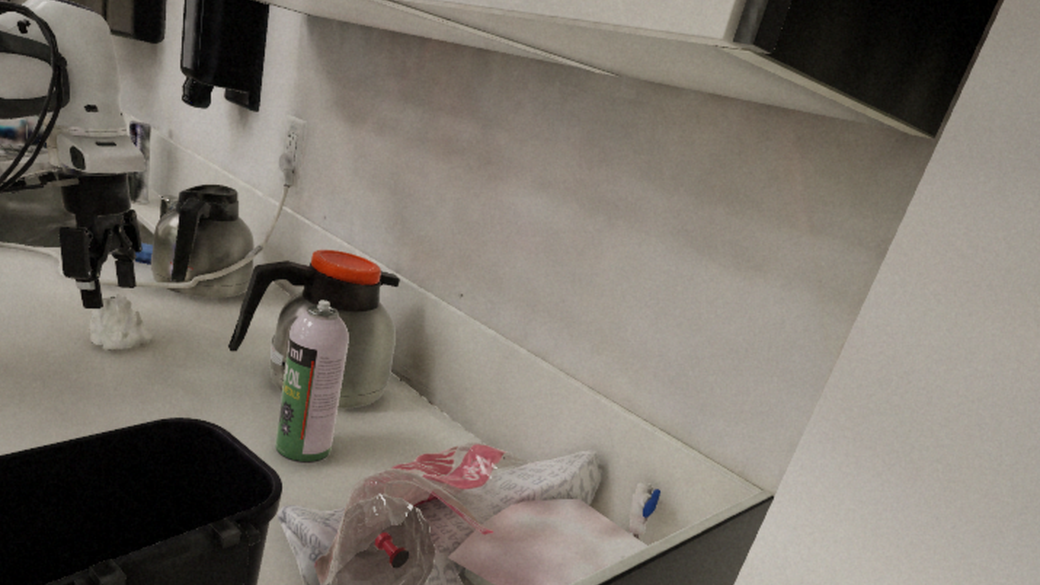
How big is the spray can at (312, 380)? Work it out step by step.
True size: about 18.5 cm
Opposite edges: (301, 462), (324, 301)
Size in the image = sqrt((324 - 301)^2 + (462 - 301)^2) = 163 px
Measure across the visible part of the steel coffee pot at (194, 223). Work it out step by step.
True size: about 15.5 cm
Opposite edges: (152, 253), (242, 220)
Size in the image = sqrt((242 - 152)^2 + (253 - 220)^2) = 96 px
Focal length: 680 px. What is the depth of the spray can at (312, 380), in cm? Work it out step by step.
Distance from the camera = focal length * true size / size in the image = 680 * 18.5 / 163 = 77.2 cm
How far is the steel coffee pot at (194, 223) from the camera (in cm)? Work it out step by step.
Distance from the camera = focal length * true size / size in the image = 680 * 15.5 / 96 = 109.8 cm
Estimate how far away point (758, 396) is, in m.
0.636
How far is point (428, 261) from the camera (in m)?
0.971
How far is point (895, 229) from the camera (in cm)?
54.0
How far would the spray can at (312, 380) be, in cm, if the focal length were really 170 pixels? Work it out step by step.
Distance from the camera = focal length * true size / size in the image = 170 * 18.5 / 163 = 19.3 cm
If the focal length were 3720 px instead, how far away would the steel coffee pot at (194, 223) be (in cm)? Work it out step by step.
Distance from the camera = focal length * true size / size in the image = 3720 * 15.5 / 96 = 600.6 cm
